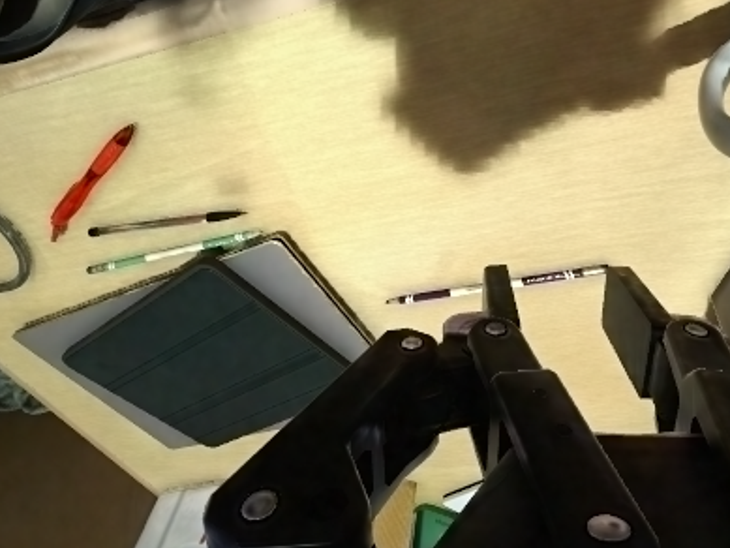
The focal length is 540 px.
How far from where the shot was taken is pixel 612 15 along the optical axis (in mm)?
268

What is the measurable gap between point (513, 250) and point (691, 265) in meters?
0.133

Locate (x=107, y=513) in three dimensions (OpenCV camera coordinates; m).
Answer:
(-0.435, 0.405, 1.040)

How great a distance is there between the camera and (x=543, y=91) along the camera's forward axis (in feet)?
1.008

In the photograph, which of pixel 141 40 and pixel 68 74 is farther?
pixel 68 74

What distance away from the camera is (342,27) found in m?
0.307

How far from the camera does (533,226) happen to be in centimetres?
38.2

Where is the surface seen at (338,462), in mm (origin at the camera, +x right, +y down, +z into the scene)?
(-3, 29, 88)

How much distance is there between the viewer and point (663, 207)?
0.347 m

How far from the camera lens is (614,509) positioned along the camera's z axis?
6.9cm

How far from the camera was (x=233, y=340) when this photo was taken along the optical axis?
0.501 meters

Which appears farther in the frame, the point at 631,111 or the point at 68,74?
the point at 68,74

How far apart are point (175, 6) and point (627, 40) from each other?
269mm

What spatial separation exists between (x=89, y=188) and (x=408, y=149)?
0.250m

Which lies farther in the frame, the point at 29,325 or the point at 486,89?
the point at 29,325

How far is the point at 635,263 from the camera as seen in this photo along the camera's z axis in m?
0.387

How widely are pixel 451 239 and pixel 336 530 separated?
0.343 metres
